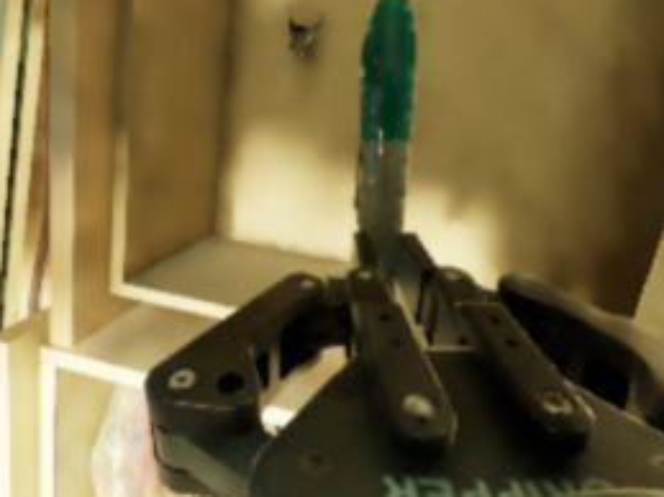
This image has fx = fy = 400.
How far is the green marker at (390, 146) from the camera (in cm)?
15.5
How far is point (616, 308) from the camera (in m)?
0.37
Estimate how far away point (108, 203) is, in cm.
26.8
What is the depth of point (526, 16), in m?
0.34
